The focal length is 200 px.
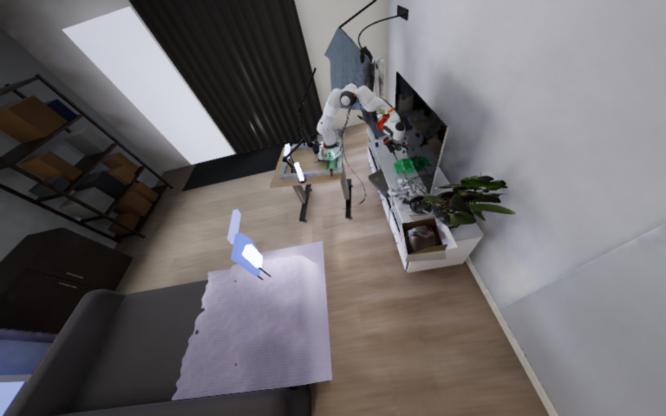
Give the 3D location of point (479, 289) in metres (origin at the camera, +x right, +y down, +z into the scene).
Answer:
(1.227, 0.677, 1.691)

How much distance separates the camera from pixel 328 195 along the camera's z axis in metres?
2.696

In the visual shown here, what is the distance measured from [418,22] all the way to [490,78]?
116.7 centimetres

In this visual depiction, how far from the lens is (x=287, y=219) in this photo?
258.4cm

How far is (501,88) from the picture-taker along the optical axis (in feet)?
3.591

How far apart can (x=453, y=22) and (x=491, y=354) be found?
2311 millimetres

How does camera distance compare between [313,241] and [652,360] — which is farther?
[313,241]

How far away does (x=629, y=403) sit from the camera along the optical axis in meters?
0.784

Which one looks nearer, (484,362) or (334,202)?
(484,362)

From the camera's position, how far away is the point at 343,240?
2234mm

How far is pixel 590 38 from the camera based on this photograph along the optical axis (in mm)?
694

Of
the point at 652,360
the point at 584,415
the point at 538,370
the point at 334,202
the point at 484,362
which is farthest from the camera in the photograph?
the point at 334,202

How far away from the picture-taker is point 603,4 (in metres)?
0.646

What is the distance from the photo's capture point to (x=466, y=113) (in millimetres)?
1431

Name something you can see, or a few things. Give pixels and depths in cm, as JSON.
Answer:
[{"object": "potted plant", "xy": [460, 204], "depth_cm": 114.8}]

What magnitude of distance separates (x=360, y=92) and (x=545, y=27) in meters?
0.907

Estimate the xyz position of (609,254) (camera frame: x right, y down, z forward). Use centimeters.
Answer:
(102.1, 17.2, 74.9)

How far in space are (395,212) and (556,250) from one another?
1014 millimetres
